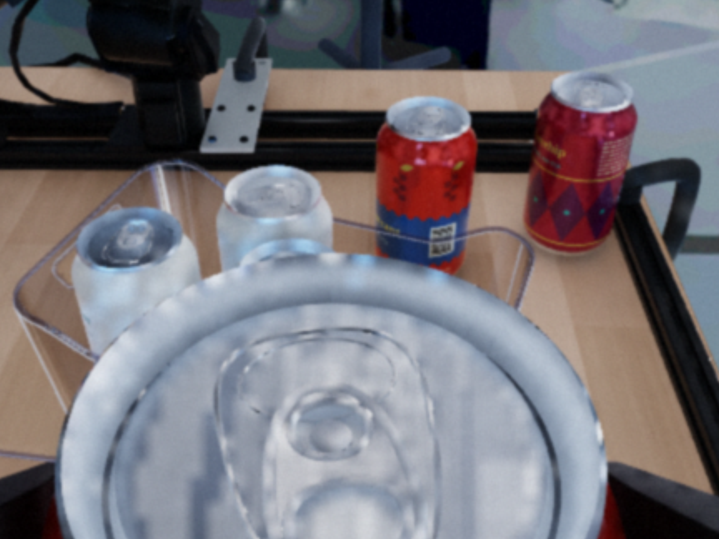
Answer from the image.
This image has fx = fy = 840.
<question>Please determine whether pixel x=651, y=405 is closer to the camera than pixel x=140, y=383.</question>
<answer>Nope.</answer>
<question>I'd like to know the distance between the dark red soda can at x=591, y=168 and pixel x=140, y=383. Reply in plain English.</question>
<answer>Roughly 51.2 centimeters.</answer>
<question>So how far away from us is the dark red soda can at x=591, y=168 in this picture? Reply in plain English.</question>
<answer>56.7 centimeters or so.</answer>
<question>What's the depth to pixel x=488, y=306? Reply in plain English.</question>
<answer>The camera is 9.9 centimeters from pixel x=488, y=306.</answer>
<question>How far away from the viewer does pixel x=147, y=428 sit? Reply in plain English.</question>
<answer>Approximately 8.8 centimeters.</answer>
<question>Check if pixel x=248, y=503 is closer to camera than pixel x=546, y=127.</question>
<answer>Yep.</answer>
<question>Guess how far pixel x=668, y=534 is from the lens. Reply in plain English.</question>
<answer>Pixel x=668, y=534 sits about 8.8 centimeters away.</answer>
